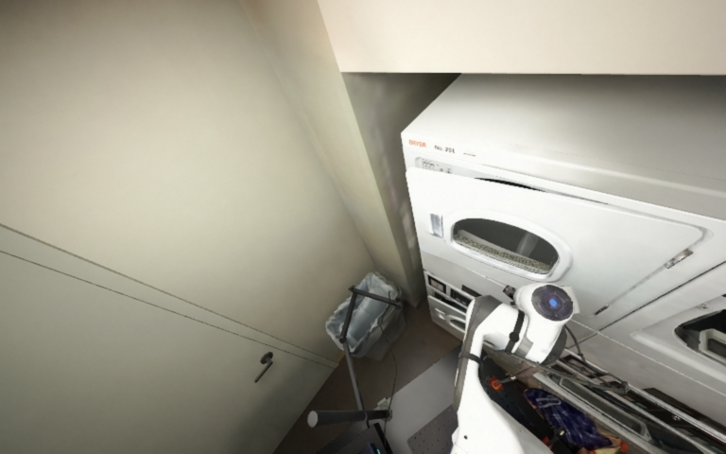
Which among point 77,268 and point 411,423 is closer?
point 77,268

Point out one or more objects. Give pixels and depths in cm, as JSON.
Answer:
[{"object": "dryer door", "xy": [457, 319], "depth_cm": 147.1}]

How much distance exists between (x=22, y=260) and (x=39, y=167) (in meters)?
0.247

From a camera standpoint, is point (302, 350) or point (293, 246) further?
point (302, 350)

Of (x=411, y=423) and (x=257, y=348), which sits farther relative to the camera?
(x=257, y=348)

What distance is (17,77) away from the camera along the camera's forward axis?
20.05 inches

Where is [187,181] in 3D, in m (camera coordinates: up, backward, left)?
(0.157, -0.807, 0.602)

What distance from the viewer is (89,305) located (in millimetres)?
735

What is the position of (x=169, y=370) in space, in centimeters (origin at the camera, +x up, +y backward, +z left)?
(-61.6, -101.2, 83.2)

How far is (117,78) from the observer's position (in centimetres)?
61.1

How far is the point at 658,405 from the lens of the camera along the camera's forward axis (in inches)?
33.43

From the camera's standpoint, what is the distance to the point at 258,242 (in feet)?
3.621

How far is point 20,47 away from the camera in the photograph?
0.499 m

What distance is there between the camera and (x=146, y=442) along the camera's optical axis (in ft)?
3.482

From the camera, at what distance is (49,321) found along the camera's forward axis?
2.240 feet

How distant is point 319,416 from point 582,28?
811 millimetres

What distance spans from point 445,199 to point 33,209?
108.6cm

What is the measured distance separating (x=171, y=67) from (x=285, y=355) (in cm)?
158.7
